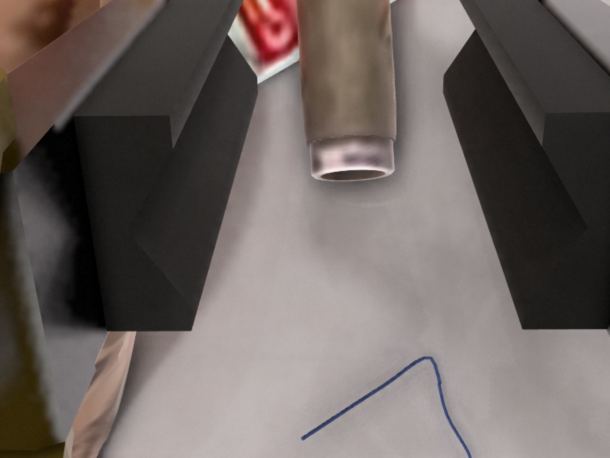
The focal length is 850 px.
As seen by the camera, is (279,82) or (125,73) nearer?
(125,73)

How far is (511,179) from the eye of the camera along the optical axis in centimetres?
8.9

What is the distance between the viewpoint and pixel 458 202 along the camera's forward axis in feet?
0.532

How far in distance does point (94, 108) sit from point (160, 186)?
1.5 cm

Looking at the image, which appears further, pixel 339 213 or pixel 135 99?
pixel 339 213

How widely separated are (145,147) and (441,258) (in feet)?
0.332

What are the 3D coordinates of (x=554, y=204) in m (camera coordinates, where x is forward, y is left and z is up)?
(0.077, -0.023, 0.002)

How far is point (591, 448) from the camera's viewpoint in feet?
0.487

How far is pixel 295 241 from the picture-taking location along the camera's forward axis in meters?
0.168

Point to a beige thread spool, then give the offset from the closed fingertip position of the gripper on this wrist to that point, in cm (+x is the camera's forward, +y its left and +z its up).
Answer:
[355,129], offset (2.1, -0.2, -1.3)

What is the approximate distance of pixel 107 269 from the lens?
73 millimetres

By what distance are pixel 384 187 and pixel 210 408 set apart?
55 mm

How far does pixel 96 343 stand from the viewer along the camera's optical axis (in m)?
0.073

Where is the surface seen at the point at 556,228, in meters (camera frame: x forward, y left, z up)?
(0.075, -0.022, 0.000)

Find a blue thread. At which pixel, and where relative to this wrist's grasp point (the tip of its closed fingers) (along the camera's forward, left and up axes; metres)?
[391,381], offset (0.019, -0.008, -0.057)

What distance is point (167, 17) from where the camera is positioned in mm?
96

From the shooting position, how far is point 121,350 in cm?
15.5

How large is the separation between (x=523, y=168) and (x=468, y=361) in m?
0.075

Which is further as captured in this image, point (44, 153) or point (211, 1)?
point (211, 1)
